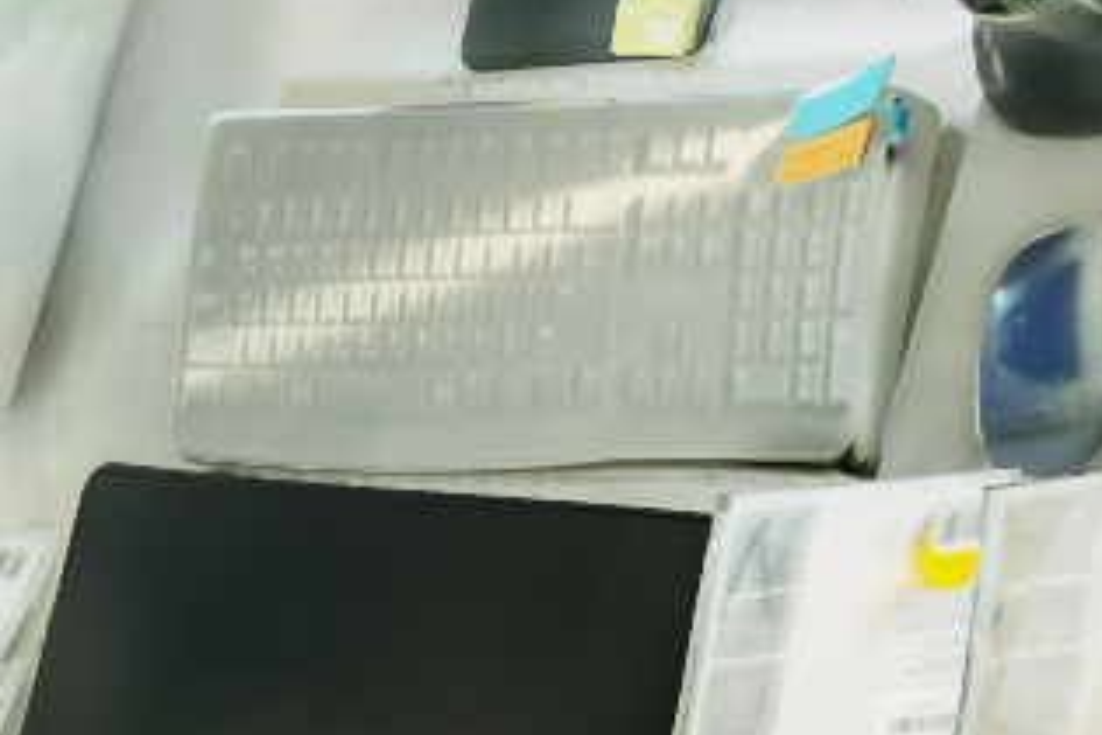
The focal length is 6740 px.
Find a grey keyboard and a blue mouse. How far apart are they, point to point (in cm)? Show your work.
Grey keyboard: at (610, 211), depth ~ 280.2 cm
Blue mouse: at (1061, 341), depth ~ 261.1 cm
Offset in the image plane ~ 20.7 cm
Depth offset = 280.2 - 261.1 = 19.1 cm
Distance = sqrt(offset in the image plane**2 + depth offset**2) = sqrt(20.7**2 + 19.1**2) = 28.2 cm
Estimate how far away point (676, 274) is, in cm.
277.2
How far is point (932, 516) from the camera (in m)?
2.558
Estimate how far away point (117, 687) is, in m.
2.981
